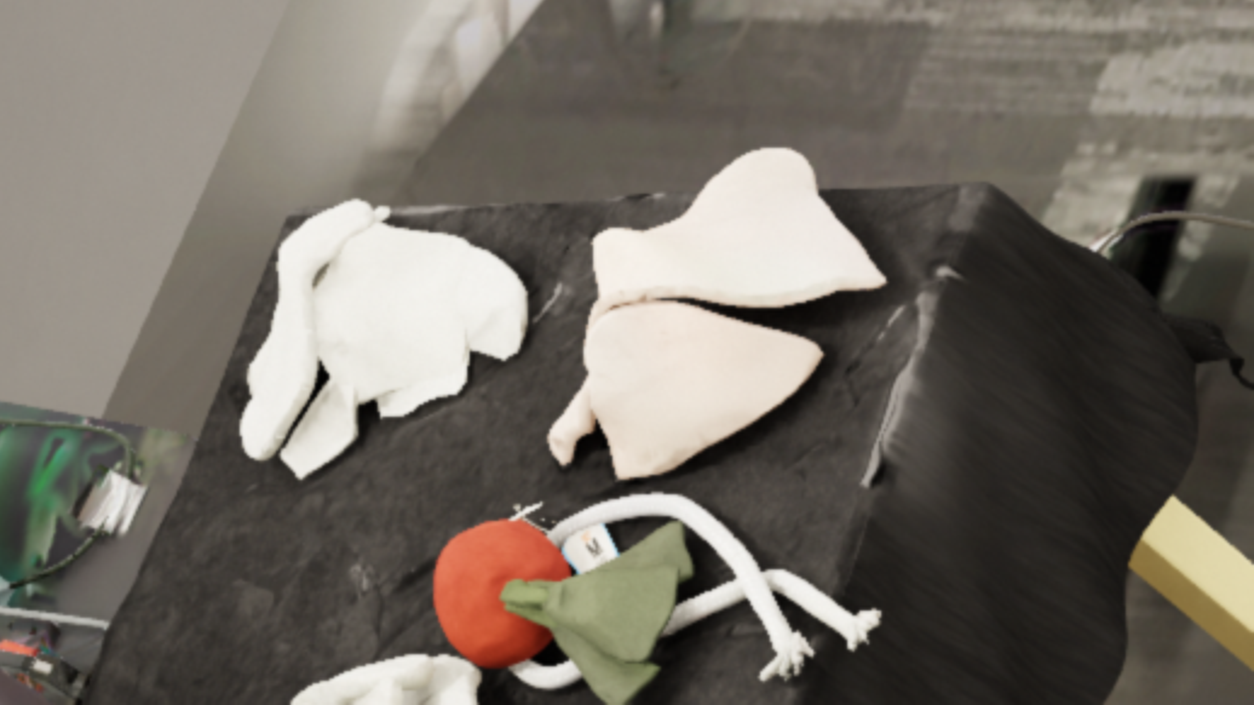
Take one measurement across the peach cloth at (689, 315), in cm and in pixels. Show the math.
Real size: about 13.2 cm
Edges: (641, 232), (752, 423)
Apparent size = sqrt((752 - 641)^2 + (423 - 232)^2) = 221 px
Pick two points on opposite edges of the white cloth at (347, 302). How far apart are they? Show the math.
Real size: about 14.0 cm
Edges: (303, 223), (408, 411)
Apparent size = sqrt((408 - 303)^2 + (411 - 223)^2) = 215 px
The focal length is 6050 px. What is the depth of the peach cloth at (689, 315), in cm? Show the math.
Depth = focal length * real size / apparent size = 6050 * 13.2 / 221 = 361.4 cm
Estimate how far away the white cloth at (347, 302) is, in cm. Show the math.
Depth = focal length * real size / apparent size = 6050 * 14.0 / 215 = 394.0 cm
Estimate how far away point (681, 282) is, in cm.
361.4
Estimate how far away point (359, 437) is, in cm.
388.5
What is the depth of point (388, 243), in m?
3.885
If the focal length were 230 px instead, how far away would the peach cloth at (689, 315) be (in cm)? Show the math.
Depth = focal length * real size / apparent size = 230 * 13.2 / 221 = 13.7 cm
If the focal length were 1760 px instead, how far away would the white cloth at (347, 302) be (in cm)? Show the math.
Depth = focal length * real size / apparent size = 1760 * 14.0 / 215 = 114.6 cm
